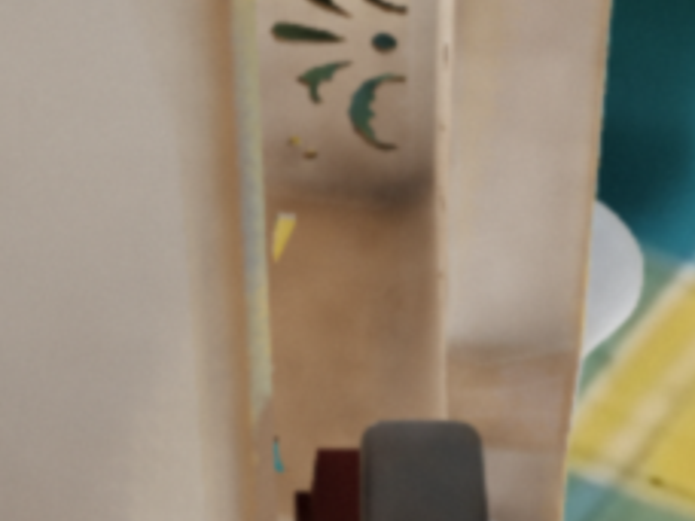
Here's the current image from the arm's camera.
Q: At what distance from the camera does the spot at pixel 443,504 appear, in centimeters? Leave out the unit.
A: 10.2
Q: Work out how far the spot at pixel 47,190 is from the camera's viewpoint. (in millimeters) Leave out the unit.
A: 73
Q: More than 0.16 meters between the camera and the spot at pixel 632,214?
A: Yes.
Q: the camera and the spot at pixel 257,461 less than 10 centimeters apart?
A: Yes.
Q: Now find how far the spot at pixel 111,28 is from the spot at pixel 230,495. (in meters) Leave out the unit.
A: 0.021
